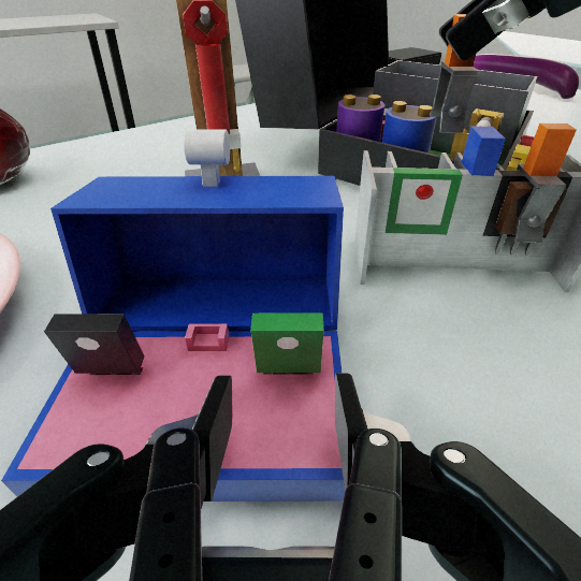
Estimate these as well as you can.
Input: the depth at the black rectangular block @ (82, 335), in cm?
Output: 16.5 centimetres.
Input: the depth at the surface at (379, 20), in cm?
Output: 40.2 centimetres.
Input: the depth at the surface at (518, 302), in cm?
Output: 25.3 centimetres.
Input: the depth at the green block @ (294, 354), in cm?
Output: 17.5 centimetres.
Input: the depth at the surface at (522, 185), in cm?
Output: 22.1 centimetres.
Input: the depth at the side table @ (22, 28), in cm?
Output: 124.8 centimetres.
